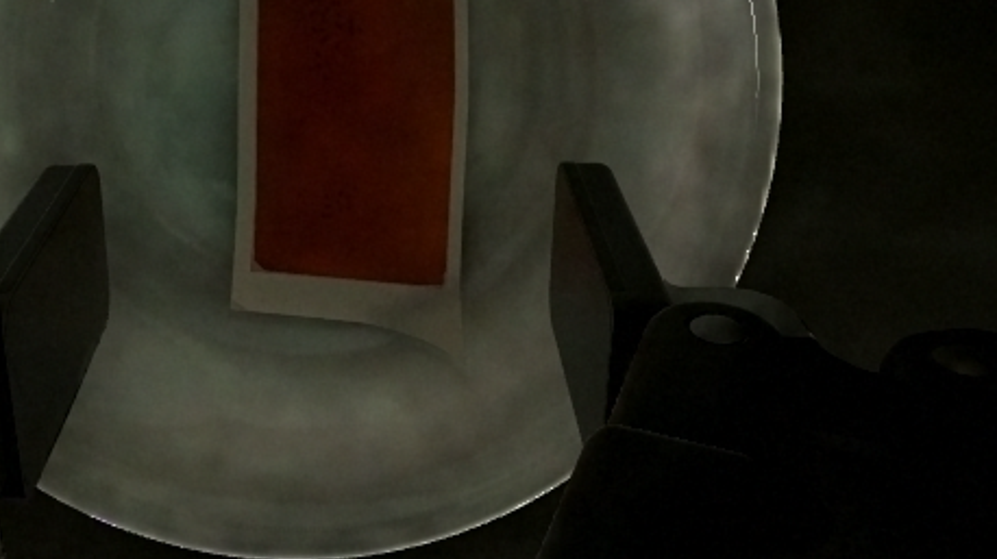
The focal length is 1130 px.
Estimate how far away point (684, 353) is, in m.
0.091
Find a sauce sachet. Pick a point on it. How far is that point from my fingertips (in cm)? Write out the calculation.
Where the fingertips would meet: at (330, 223), depth ≈ 14.5 cm
Sauce sachet: at (308, 38), depth ≈ 17.3 cm
Forward = object depth − fingertip depth = 17.3 − 14.5 = 2.8 cm
Right of the fingertips ≈ -0.5 cm
Down from the fingertips ≈ -2.7 cm
Straight-line distance = √(forward² + right² + down²) = √(2.8² + (-0.5)² + (-2.7)²) = 3.9 cm
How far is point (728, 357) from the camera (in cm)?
9.0
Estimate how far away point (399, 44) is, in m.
0.174
